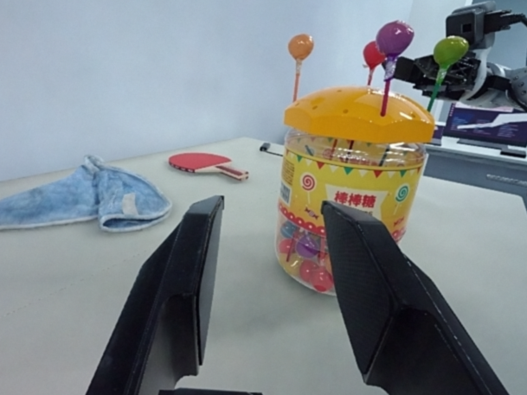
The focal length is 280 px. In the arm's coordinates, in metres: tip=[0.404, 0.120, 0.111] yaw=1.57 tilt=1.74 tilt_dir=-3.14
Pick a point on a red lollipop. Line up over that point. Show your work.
Red lollipop: pixel (369, 52)
Going straight down, the gripper lands: below the picture
Offset right in the picture ≈ 0.128 m
Offset up in the picture ≈ 0.271 m
Picture right, in the arm's axes = (cos(yaw), sin(yaw)) = (cos(1.57), sin(1.57)) = (0.001, 1.000)
Picture up, in the arm's axes = (-sin(yaw), cos(yaw)) = (-1.000, 0.001)
Move = offset right * picture right + offset up * picture up = 0.128 * (0.001, 1.000) + 0.271 * (-1.000, 0.001) = (-0.271, 0.128) m
Target = tip + move = (0.404, 0.120) + (-0.271, 0.128) = (0.133, 0.248) m
Length of the move = sqrt((-0.271)^2 + 0.128^2) = 0.300 m
Already lined up (within 0.02 m)? 0.300 >= 0.02, so no
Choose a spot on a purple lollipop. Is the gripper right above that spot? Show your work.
Purple lollipop: pixel (392, 43)
Going straight down, the gripper lands: below the picture
Offset right in the picture ≈ 0.096 m
Offset up in the picture ≈ 0.146 m
Picture right, in the arm's axes = (cos(yaw), sin(yaw)) = (cos(1.57), sin(1.57)) = (0.001, 1.000)
Picture up, in the arm's axes = (-sin(yaw), cos(yaw)) = (-1.000, 0.001)
Move = offset right * picture right + offset up * picture up = 0.096 * (0.001, 1.000) + 0.146 * (-1.000, 0.001) = (-0.146, 0.096) m
Target = tip + move = (0.404, 0.120) + (-0.146, 0.096) = (0.258, 0.216) m
Length of the move = sqrt((-0.146)^2 + 0.096^2) = 0.175 m
Lined up (within 0.02 m)? 0.175 >= 0.02, so no
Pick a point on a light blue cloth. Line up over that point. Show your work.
Light blue cloth: pixel (91, 199)
Going straight down, the gripper lands: below the picture
Offset right in the picture ≈ -0.261 m
Offset up in the picture ≈ 0.322 m
Picture right, in the arm's axes = (cos(yaw), sin(yaw)) = (cos(1.57), sin(1.57)) = (0.001, 1.000)
Picture up, in the arm's axes = (-sin(yaw), cos(yaw)) = (-1.000, 0.001)
Move = offset right * picture right + offset up * picture up = -0.261 * (0.001, 1.000) + 0.322 * (-1.000, 0.001) = (-0.322, -0.261) m
Target = tip + move = (0.404, 0.120) + (-0.322, -0.261) = (0.082, -0.141) m
Length of the move = sqrt((-0.322)^2 + (-0.261)^2) = 0.414 m
Already lined up (within 0.02 m)? 0.414 >= 0.02, so no
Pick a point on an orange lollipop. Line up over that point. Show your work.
Orange lollipop: pixel (296, 45)
Going straight down, the gripper lands: below the picture
Offset right in the picture ≈ 0.035 m
Offset up in the picture ≈ 0.232 m
Picture right, in the arm's axes = (cos(yaw), sin(yaw)) = (cos(1.57), sin(1.57)) = (0.001, 1.000)
Picture up, in the arm's axes = (-sin(yaw), cos(yaw)) = (-1.000, 0.001)
Move = offset right * picture right + offset up * picture up = 0.035 * (0.001, 1.000) + 0.232 * (-1.000, 0.001) = (-0.232, 0.035) m
Target = tip + move = (0.404, 0.120) + (-0.232, 0.035) = (0.172, 0.155) m
Length of the move = sqrt((-0.232)^2 + 0.035^2) = 0.235 m
Already lined up (within 0.02 m)? 0.235 >= 0.02, so no
